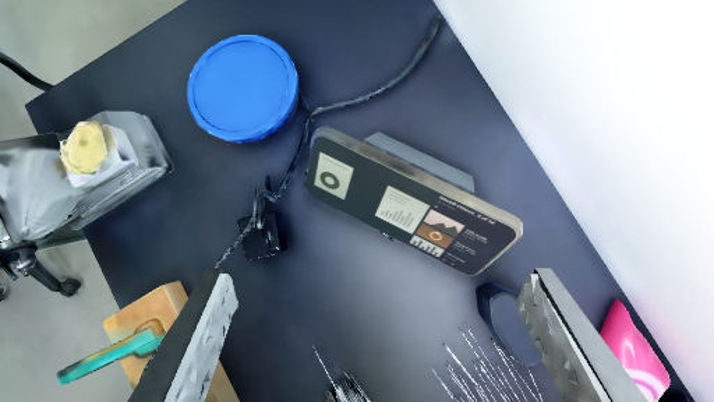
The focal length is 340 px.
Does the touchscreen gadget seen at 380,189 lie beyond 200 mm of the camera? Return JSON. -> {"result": true}
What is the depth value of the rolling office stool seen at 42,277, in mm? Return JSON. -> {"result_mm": 1125}
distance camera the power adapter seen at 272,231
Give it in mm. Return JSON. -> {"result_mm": 288}
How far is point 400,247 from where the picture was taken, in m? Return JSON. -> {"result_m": 0.302}
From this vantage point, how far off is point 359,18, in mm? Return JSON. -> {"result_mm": 320}
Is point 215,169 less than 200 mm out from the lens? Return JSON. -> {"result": false}
